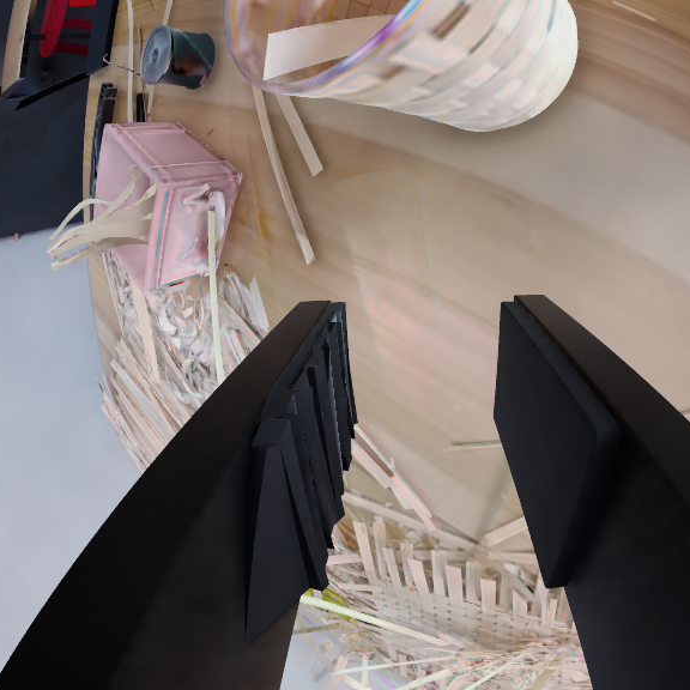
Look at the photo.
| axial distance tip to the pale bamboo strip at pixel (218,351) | 6.6 inches. |
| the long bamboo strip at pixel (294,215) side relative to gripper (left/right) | Left. |
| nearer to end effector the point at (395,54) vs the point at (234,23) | The point at (395,54). |
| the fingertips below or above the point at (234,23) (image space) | Below. |
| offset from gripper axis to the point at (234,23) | Left by 2.1 inches, up by 3.5 inches. |
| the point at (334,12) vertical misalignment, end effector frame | Up by 4.1 inches. |
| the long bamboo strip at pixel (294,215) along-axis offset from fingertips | 6.3 inches. |
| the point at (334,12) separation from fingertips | 5.0 inches. |
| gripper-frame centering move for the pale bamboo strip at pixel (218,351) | Left by 5.4 inches, down by 2.8 inches. |
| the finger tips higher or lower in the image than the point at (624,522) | Higher. |
